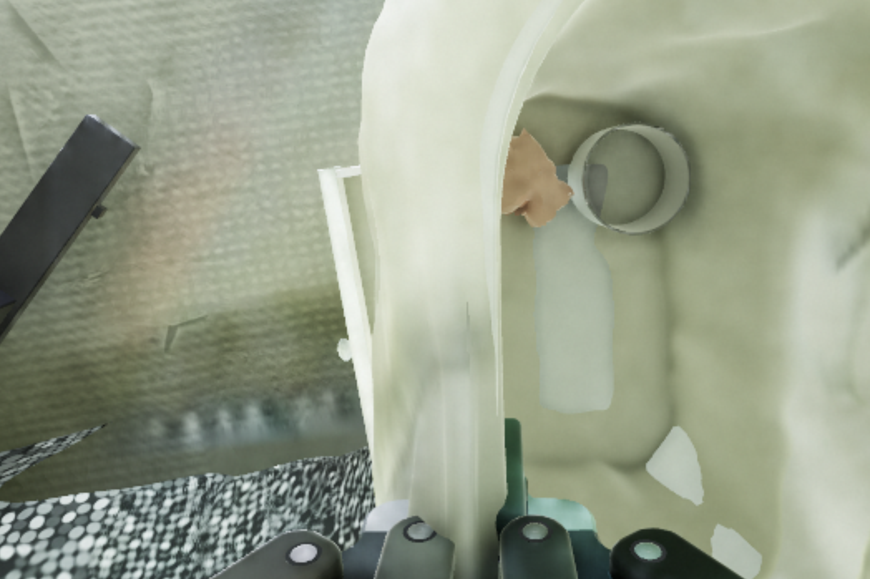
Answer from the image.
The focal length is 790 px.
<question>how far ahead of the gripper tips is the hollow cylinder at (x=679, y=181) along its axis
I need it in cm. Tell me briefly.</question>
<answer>23.2 cm along the approach axis.</answer>
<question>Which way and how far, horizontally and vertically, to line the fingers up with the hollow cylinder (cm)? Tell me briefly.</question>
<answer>Roughly 9.4 cm right and 1.2 cm up.</answer>
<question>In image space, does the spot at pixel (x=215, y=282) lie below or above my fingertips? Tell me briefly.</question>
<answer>The spot at pixel (x=215, y=282) appears above the fingertips in the shot.</answer>
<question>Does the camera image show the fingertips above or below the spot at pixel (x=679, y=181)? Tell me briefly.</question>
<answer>In the camera image, the fingertips are below the spot at pixel (x=679, y=181).</answer>
